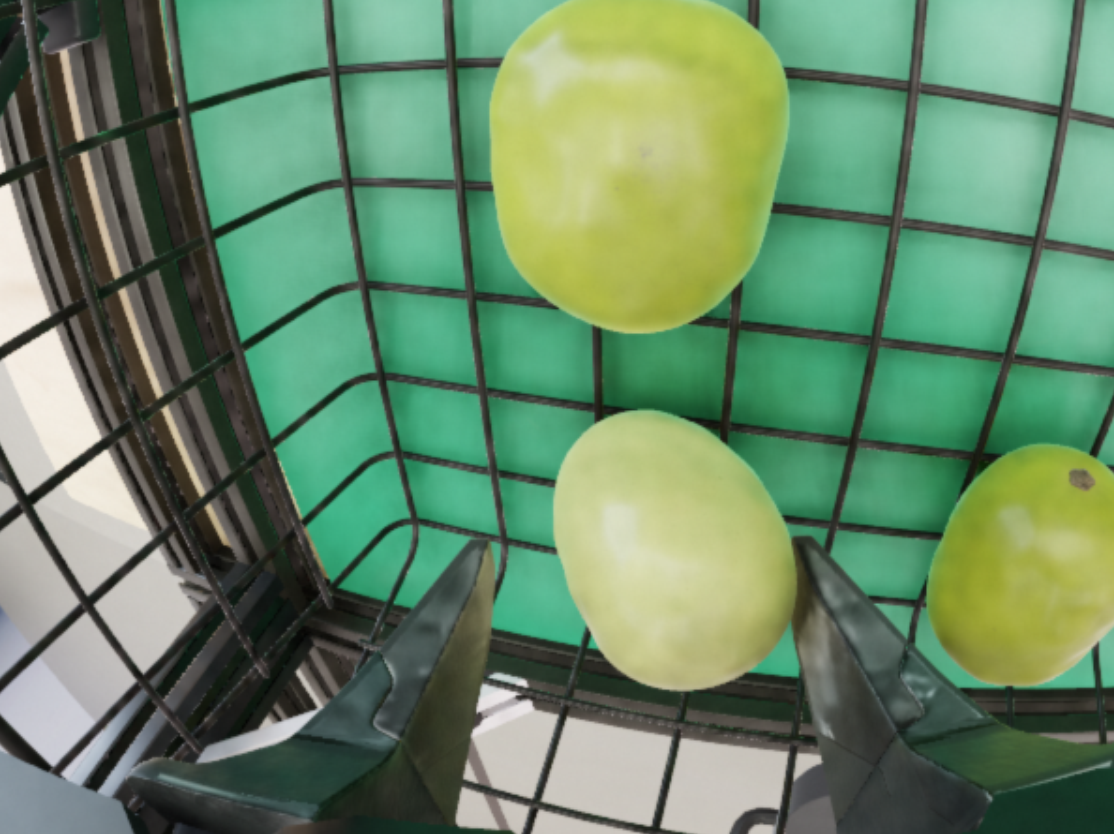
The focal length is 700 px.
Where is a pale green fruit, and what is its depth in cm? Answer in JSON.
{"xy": [644, 499], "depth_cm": 11.5}
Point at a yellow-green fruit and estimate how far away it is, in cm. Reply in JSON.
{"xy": [1019, 574], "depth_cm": 10.7}
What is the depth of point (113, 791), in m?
0.129
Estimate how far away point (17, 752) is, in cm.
7.9
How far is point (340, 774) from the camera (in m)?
0.069
